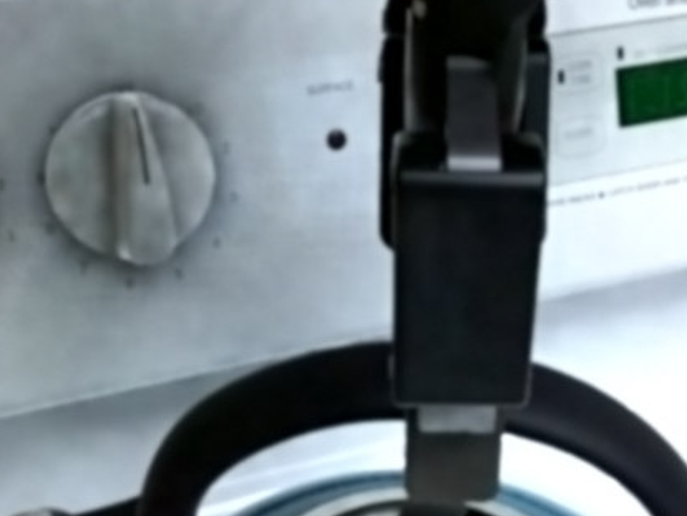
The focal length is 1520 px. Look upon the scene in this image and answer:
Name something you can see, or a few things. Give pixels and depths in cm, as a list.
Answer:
- stove knob (116,188): 47.7 cm

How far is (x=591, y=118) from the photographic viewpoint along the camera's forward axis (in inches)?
21.47

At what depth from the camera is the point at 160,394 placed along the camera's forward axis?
58.6 cm

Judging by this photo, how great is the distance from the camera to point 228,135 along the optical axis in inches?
19.77

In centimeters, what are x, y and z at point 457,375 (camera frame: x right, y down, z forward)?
(2.2, 2.3, 29.2)

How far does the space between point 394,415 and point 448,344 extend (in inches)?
3.39

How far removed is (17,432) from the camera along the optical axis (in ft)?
1.874

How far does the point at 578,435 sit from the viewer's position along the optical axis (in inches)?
14.61

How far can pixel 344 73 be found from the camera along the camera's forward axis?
512mm

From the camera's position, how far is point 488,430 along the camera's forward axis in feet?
1.045

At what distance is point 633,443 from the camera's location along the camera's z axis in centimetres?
37.8

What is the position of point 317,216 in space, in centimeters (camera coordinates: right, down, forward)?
(-0.8, -1.4, 51.7)

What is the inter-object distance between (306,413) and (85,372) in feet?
0.484
